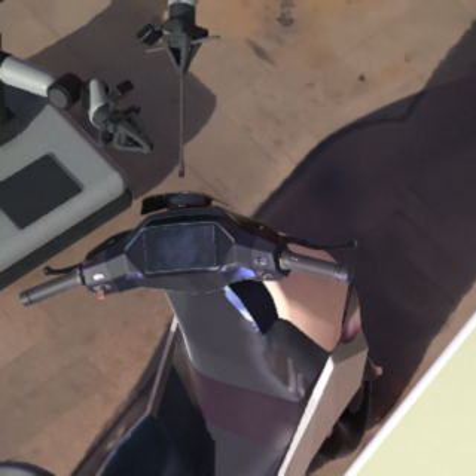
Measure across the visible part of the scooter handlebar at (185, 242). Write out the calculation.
Real size ≈ 17.7 cm
Opposite edges: (183, 208), (189, 292)
Size in pixels = √((189 − 183)² + (292 − 208)²) = 84 px
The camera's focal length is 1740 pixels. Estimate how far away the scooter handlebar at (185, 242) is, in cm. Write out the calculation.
Depth = focal length × real size ÷ size in pixels = 1740 × 17.7 ÷ 84 = 366.6 cm
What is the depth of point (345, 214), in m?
4.842
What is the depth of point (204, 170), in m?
4.857
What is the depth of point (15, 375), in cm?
442.8
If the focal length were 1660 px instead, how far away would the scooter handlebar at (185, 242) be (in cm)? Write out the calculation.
Depth = focal length × real size ÷ size in pixels = 1660 × 17.7 ÷ 84 = 349.8 cm
